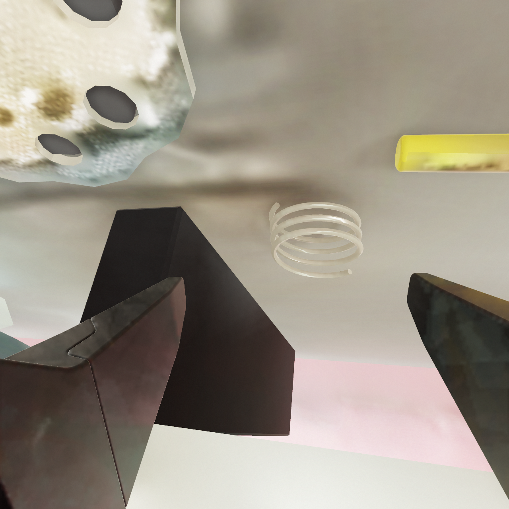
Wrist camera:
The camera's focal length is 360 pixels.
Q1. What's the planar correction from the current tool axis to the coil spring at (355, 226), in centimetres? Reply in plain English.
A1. 2.9 cm right and 0.6 cm up should do it.

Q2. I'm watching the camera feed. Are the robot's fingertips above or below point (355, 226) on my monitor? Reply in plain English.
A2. In the 2D image, the robot's fingertips are below point (355, 226).

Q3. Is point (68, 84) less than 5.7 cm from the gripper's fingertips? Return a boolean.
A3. false

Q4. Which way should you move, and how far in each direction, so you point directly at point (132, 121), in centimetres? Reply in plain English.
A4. Go 5.1 cm left and 4.8 cm up.

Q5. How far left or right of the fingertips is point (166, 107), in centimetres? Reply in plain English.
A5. 3.8 cm left, more or less.

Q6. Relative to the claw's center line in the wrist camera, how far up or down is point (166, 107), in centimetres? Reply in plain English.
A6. Approximately 5.2 cm up.

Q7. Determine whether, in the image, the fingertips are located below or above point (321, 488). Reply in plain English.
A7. The fingertips appear above point (321, 488) in the image.

